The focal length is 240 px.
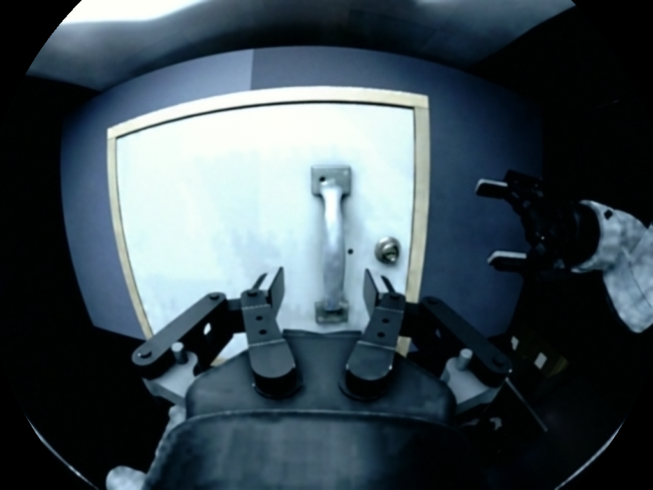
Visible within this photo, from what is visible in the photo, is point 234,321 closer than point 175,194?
Yes

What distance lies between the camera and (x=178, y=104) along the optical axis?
0.315 m

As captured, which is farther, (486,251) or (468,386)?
(486,251)

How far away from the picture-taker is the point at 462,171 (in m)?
0.375

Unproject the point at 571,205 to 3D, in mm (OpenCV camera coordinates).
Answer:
(278, -45, 165)

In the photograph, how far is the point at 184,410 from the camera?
0.405 metres

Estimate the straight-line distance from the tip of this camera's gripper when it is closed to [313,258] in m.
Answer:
0.041

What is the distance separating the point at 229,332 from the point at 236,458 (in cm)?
9.7

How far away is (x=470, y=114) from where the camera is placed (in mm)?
344

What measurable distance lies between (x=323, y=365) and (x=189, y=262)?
0.561 feet

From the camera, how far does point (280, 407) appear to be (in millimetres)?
52

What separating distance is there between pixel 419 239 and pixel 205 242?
0.591ft

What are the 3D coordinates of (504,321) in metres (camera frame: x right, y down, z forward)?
(0.471, 0.201, 0.485)

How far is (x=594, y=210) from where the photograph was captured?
153 millimetres

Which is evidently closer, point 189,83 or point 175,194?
point 175,194

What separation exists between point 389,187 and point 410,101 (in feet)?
0.244

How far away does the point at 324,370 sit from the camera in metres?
0.067

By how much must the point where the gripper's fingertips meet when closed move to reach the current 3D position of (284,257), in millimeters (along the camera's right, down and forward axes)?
(-33, -15, 36)

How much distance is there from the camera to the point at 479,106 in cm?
33.9

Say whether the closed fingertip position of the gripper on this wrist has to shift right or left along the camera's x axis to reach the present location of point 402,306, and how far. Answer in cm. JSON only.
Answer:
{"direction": "right", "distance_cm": 3.6}

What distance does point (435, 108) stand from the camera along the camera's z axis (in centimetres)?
34.1

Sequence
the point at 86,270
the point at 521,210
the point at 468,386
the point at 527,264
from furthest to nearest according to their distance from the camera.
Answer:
the point at 86,270, the point at 521,210, the point at 527,264, the point at 468,386

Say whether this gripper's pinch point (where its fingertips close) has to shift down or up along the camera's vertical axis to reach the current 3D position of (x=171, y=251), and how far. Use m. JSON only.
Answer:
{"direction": "up", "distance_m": 0.019}

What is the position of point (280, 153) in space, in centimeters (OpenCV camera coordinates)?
(-3.4, -6.8, 16.8)

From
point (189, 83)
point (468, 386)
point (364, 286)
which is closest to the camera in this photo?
point (468, 386)

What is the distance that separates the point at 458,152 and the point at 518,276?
0.348 metres

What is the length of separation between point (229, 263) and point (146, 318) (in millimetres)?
136
